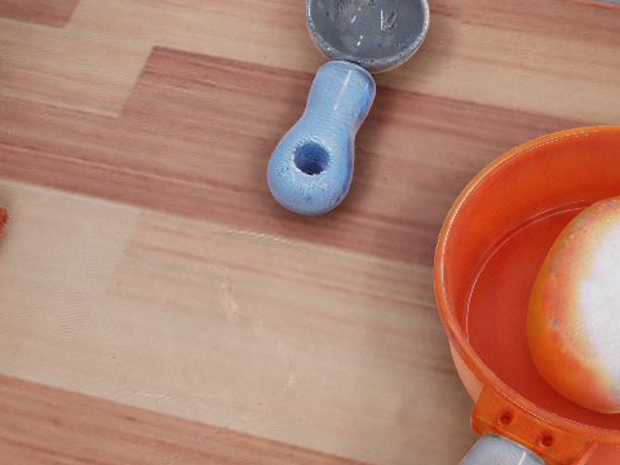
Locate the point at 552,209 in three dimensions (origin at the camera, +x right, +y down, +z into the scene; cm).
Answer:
(6.6, -0.6, 34.9)

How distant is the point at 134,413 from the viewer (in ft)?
1.075

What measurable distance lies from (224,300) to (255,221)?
27 mm

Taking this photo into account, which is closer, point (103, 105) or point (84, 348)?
point (84, 348)

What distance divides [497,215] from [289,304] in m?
0.060

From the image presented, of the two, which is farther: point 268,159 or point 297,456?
point 268,159

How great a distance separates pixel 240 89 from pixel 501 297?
10.8 centimetres

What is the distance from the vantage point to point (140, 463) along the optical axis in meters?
0.320

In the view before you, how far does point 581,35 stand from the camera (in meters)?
0.392

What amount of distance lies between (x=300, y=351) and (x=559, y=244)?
0.072 m

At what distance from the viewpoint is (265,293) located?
0.346 meters

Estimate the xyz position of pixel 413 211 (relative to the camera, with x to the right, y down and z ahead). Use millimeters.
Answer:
(29, -6, 358)

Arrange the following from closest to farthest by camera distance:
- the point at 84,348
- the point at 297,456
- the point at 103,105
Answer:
the point at 297,456 → the point at 84,348 → the point at 103,105

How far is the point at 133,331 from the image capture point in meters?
0.342

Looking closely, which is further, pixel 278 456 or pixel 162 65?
pixel 162 65

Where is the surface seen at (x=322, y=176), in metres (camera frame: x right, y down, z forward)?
(0.003, -0.015, 0.348)

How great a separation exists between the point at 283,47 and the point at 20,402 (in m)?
0.138

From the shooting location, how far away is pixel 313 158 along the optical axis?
35.8cm

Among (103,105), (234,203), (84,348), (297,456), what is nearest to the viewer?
(297,456)

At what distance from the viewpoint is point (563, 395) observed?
1.023 feet

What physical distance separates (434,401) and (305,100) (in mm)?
108

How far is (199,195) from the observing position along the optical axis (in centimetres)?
36.7

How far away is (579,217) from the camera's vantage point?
0.324 m
